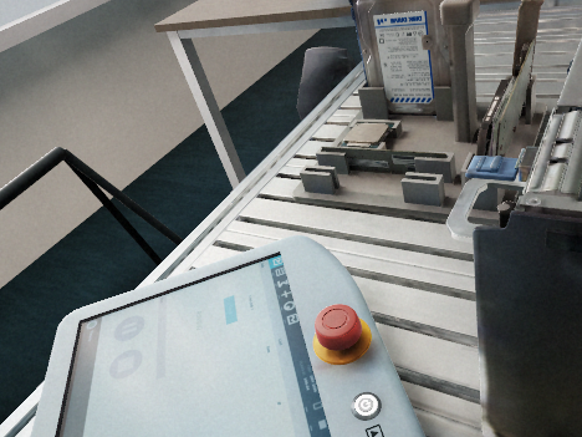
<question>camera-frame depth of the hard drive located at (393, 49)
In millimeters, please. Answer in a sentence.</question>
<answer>The hard drive located at (393, 49) has a depth from the camera of 536 millimeters.</answer>
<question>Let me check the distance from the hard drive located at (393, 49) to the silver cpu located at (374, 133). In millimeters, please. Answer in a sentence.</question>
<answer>From the hard drive located at (393, 49) to the silver cpu located at (374, 133) it is 93 millimeters.</answer>
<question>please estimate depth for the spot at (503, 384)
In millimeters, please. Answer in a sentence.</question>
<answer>Measured from the camera, the spot at (503, 384) is 226 millimeters away.</answer>
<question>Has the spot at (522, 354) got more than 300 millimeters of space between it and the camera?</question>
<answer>No</answer>
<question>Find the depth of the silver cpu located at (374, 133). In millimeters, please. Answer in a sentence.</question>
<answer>The silver cpu located at (374, 133) appears at a camera distance of 541 millimeters.</answer>
